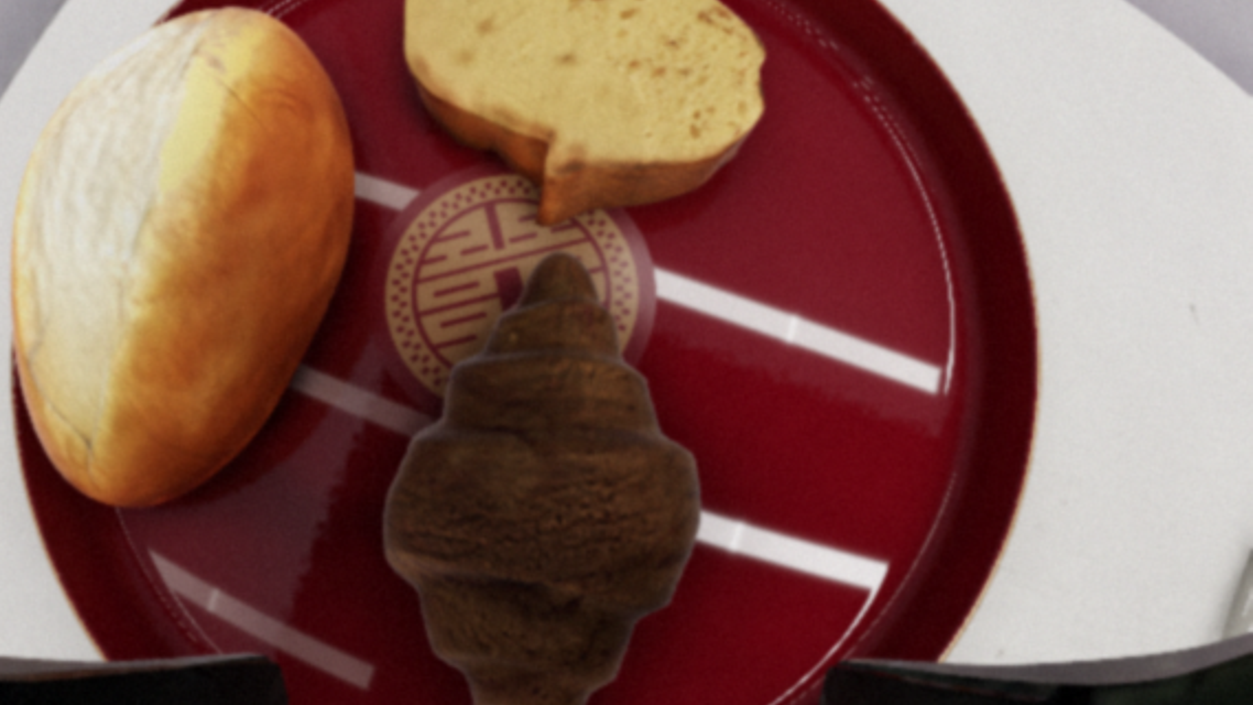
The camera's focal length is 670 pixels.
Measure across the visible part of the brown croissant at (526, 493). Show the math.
True size ≈ 6.3 cm
Edges: (431, 423), (671, 600)
Size in pixels = √((671 - 431)² + (600 - 423)²) = 298 px
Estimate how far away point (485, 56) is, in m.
0.179
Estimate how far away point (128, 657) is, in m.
0.136
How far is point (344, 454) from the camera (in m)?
0.170
